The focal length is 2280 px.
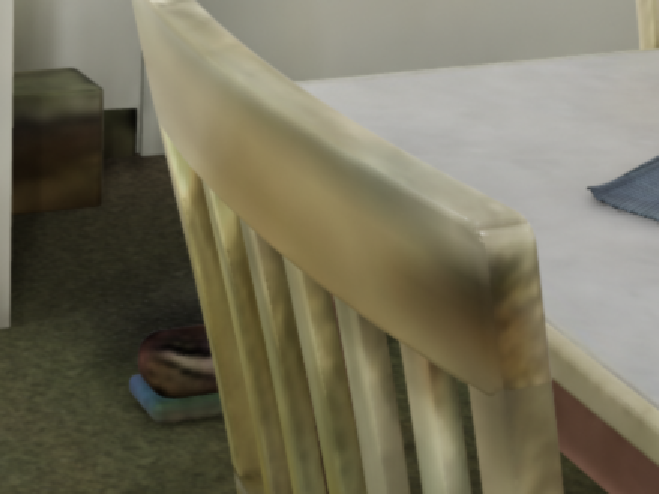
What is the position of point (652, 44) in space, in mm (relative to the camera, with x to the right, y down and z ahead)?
(250, -157, 1767)

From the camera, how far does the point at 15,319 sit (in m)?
2.982

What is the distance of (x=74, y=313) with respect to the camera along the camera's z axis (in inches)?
118.55

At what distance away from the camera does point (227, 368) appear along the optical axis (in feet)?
4.688

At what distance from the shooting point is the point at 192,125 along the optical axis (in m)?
1.260

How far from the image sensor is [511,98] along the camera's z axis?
5.233 feet

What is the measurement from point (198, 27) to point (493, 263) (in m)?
0.296

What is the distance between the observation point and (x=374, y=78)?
1.615 metres

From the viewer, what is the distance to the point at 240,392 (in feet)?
4.726

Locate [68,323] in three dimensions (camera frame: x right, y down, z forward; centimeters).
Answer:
(-34.2, 10.0, 298.0)

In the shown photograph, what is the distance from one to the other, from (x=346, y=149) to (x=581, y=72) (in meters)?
0.620

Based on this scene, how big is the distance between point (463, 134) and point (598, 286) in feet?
0.821

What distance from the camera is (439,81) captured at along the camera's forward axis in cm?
161.8

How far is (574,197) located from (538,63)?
26.8 centimetres

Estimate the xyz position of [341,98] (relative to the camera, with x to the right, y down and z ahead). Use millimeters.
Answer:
(8, -103, 1572)

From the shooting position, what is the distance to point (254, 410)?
138.6 cm
